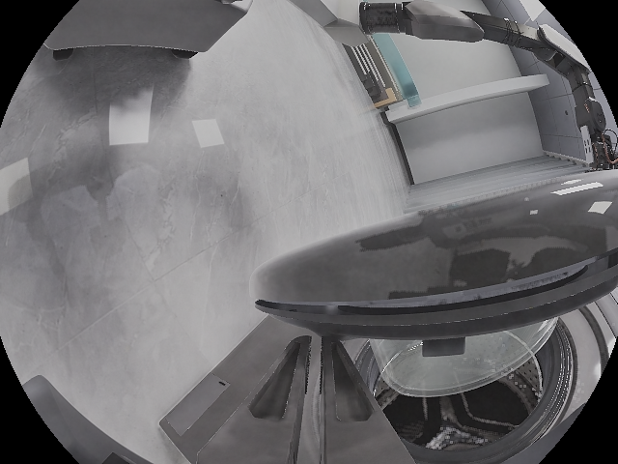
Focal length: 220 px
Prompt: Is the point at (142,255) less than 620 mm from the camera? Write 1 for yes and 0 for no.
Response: 1

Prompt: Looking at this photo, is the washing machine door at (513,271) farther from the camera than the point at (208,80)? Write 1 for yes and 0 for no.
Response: 0

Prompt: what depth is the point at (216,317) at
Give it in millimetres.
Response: About 450 mm

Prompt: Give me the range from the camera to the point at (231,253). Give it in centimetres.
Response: About 52.1 cm

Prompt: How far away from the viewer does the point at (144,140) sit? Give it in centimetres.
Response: About 36.2 cm

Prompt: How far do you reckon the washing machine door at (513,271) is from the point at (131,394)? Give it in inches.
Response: About 20.2 in

